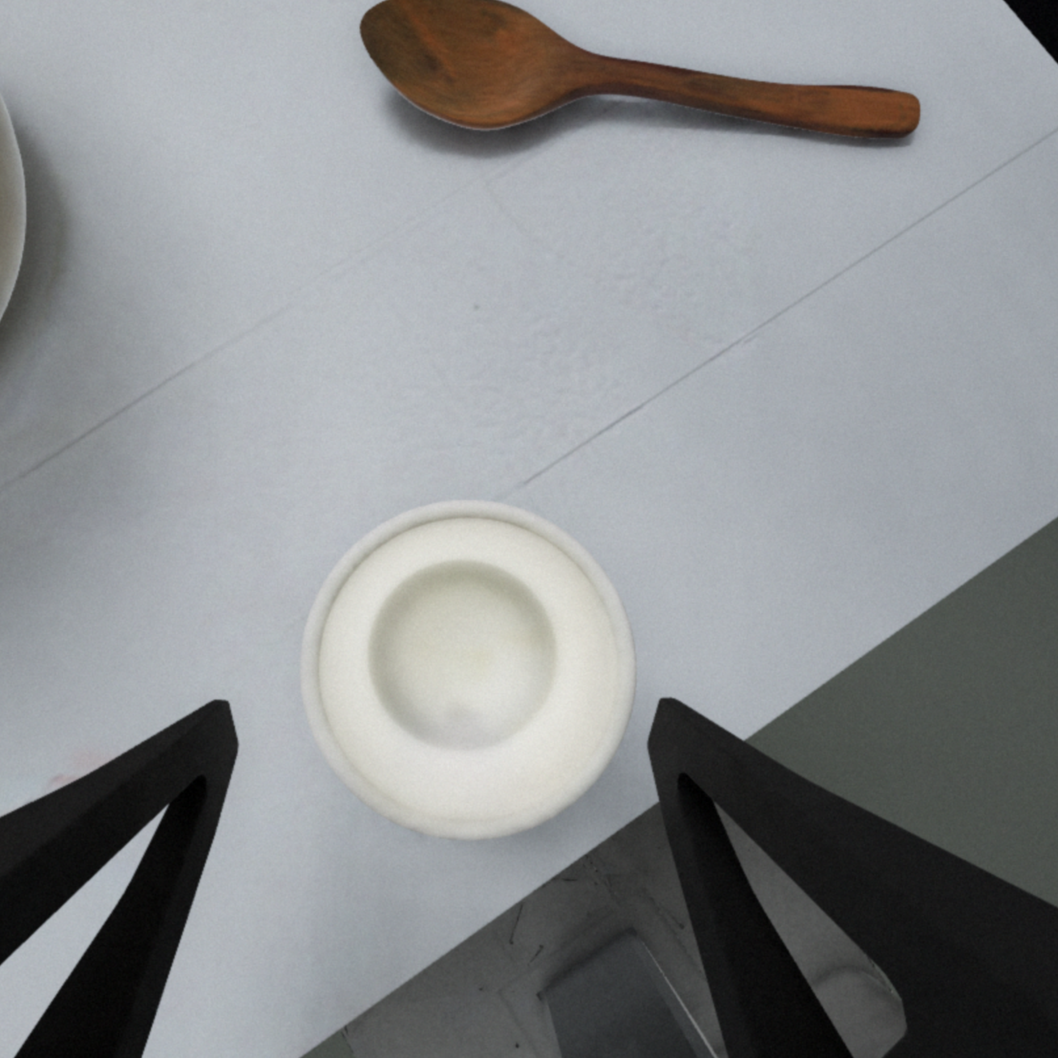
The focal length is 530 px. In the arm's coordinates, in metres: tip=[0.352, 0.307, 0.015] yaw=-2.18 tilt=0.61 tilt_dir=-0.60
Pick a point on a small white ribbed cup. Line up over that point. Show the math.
Small white ribbed cup: pixel (436, 620)
Spot straight below the gripper: (445, 694)
Offset right in the image ≈ -0.003 m
Offset up in the image ≈ 0.022 m
Image right, in the arm's axes = (cos(yaw), sin(yaw)) = (cos(-2.18), sin(-2.18)) = (-0.572, -0.820)
Image up, in the arm's axes = (-sin(yaw), cos(yaw)) = (0.820, -0.572)
Move = offset right × image right + offset up × image up = -0.003 × (-0.572, -0.820) + 0.022 × (0.820, -0.572) = (0.020, -0.010) m
Target = tip + move = (0.352, 0.307) + (0.020, -0.010) = (0.372, 0.297) m
Distance to move = √(0.020² + (-0.010)²) = 0.022 m
Lined up before the move (within 0.02 m)? 0.022 ≥ 0.02, so no
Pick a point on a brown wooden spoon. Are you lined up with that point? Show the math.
Brown wooden spoon: pixel (498, 58)
Spot straight below the gripper: (445, 694)
Offset right in the image ≈ 0.013 m
Offset up in the image ≈ 0.212 m
Image right, in the arm's axes = (cos(yaw), sin(yaw)) = (cos(-2.18), sin(-2.18)) = (-0.572, -0.820)
Image up, in the arm's axes = (-sin(yaw), cos(yaw)) = (0.820, -0.572)
Move = offset right × image right + offset up × image up = 0.013 × (-0.572, -0.820) + 0.212 × (0.820, -0.572) = (0.166, -0.132) m
Target = tip + move = (0.352, 0.307) + (0.166, -0.132) = (0.518, 0.175) m
Distance to move = √(0.166² + (-0.132)²) = 0.212 m
Lined up (within 0.02 m)? 0.212 ≥ 0.02, so no
